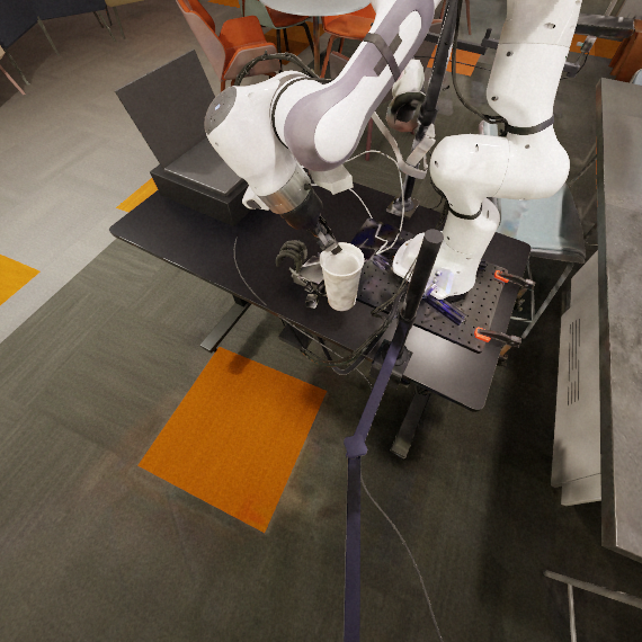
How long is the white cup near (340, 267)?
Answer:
Roughly 6.2 inches
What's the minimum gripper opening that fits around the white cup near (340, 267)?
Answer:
Roughly 3.0 inches
